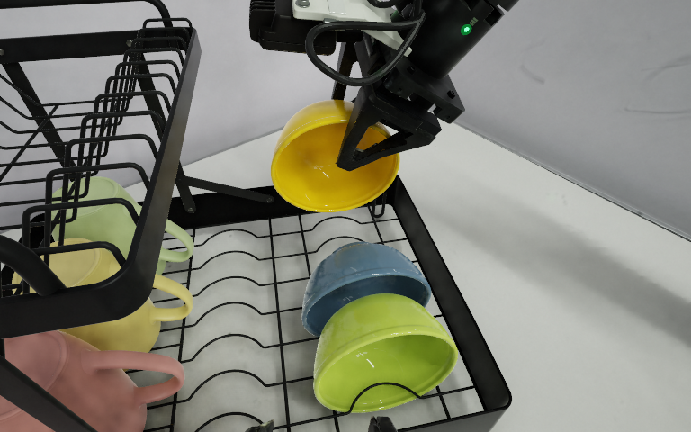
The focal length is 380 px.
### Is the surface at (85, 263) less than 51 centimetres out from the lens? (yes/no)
Yes.

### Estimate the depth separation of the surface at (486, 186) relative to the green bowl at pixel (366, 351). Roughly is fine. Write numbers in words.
Twenty-two centimetres.

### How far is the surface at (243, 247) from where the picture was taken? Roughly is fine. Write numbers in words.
Forty-seven centimetres.

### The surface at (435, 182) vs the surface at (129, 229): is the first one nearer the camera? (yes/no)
No.

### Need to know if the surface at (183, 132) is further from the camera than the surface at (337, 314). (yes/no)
No.

